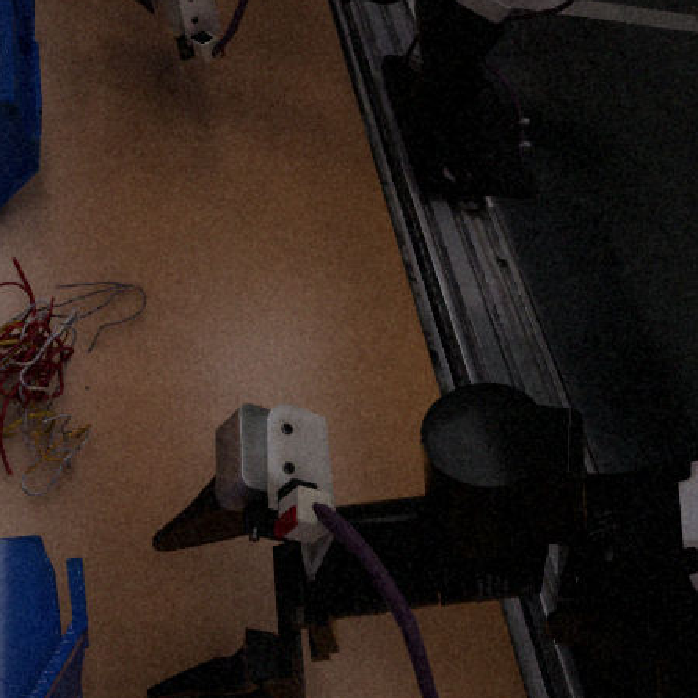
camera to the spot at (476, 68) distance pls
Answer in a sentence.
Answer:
It's about 33.9 inches away.
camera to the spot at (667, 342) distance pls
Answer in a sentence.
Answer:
It's about 34.5 inches away.
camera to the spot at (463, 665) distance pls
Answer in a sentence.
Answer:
It's about 24.4 inches away.
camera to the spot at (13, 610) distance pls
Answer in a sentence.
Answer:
It's about 16.7 inches away.
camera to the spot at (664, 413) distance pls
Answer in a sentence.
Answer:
It's about 32.2 inches away.
